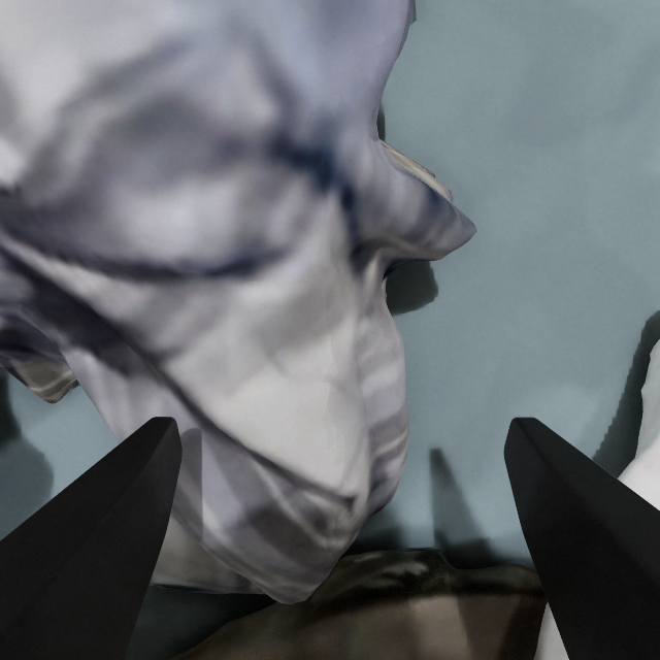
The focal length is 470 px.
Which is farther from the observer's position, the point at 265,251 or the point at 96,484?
the point at 265,251

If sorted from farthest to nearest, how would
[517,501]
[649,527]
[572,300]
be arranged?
[572,300] > [517,501] > [649,527]

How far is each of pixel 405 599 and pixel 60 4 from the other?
0.166m

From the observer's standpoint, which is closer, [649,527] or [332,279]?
[649,527]

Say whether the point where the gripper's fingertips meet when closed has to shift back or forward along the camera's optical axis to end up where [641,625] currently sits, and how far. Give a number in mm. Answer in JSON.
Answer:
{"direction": "back", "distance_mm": 36}

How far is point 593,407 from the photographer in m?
0.168

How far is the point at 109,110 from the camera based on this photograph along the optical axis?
0.078 m

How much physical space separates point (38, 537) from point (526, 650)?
0.134m

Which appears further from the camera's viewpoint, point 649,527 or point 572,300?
point 572,300

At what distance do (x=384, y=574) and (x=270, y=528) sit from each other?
6.0cm

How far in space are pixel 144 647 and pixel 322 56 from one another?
177mm

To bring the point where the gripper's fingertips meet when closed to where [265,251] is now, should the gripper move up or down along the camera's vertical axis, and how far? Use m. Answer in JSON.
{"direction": "up", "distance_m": 0.036}

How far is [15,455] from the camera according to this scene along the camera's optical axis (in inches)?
6.58

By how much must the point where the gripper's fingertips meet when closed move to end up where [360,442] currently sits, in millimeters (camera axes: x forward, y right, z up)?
(17, 5, -5)

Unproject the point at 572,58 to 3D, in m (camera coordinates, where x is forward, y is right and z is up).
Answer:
(0.185, 0.095, 0.106)

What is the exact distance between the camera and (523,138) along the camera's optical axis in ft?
0.591

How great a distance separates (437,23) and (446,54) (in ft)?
0.048

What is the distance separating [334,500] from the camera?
10.9cm

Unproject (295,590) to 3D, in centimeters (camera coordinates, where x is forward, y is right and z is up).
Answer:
(12.2, -0.9, -6.7)

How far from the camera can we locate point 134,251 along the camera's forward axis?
0.301 ft

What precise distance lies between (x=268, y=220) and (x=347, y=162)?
19 mm

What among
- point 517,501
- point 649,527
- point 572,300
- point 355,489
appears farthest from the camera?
point 572,300

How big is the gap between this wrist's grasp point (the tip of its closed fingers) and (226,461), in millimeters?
33

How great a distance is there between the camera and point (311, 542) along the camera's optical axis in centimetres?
11.1

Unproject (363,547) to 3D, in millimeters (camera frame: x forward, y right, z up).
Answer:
(161, 11, -74)

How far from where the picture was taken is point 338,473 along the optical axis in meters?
0.105

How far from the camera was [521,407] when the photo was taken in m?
0.168
